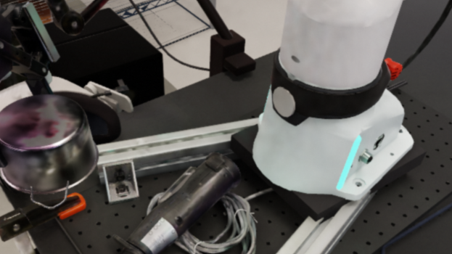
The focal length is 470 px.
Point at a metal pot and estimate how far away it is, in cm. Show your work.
Position in the image: (38, 146)
Opposite edges: (8, 163), (91, 135)
Size in pixels = √((91 − 8)² + (163 − 135)²) = 88 px
True size ≈ 7.8 cm
Depth = focal length × true size ÷ size in pixels = 470 × 7.8 ÷ 88 = 41.7 cm
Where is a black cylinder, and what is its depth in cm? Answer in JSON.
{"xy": [163, 218], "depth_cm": 54.1}
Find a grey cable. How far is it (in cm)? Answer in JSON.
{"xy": [232, 202], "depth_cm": 58.8}
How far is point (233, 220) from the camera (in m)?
0.575
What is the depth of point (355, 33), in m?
0.433
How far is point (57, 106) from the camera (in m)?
0.446
